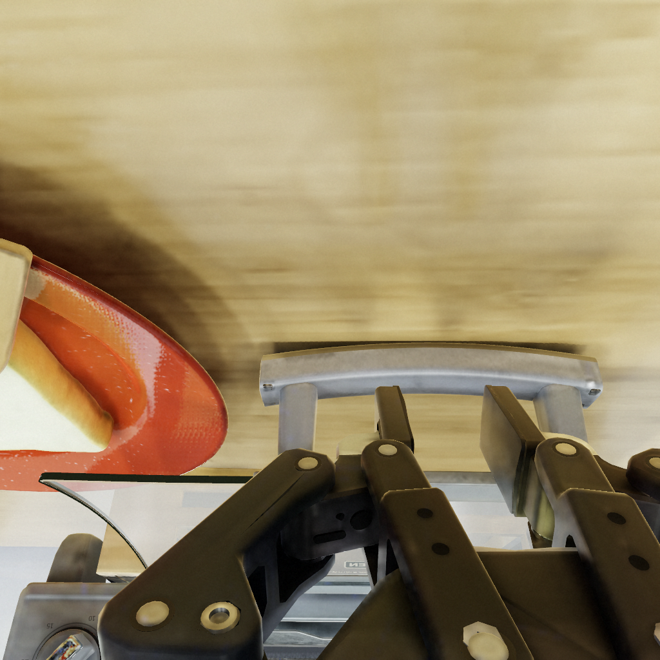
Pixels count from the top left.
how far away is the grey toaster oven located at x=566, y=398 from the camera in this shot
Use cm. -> Around 21.1cm.
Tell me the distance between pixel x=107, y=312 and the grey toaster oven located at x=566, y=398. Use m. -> My estimate is 0.165m.
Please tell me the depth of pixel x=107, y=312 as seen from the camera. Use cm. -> Approximately 17.0cm.
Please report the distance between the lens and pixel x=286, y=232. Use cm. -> Pixel x=286, y=232 sits about 17.2cm away.
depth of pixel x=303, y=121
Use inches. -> About 5.4in from the camera.
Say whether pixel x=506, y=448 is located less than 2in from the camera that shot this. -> no
